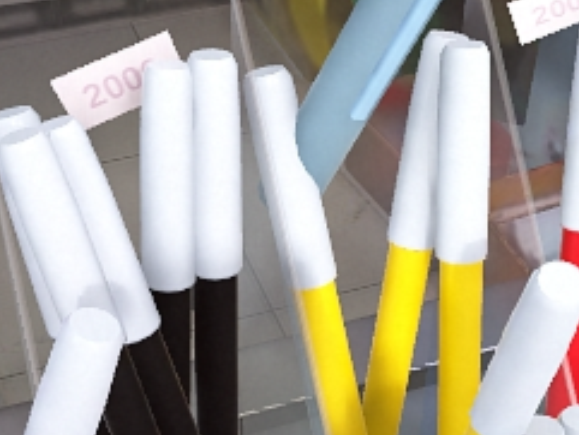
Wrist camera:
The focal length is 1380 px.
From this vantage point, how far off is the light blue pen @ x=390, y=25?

8.5 inches.

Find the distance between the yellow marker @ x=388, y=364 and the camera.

10.5 inches.

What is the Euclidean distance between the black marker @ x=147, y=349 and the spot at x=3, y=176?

1.5 inches.

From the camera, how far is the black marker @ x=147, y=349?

9.6 inches.

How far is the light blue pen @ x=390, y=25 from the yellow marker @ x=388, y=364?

3.0 inches.

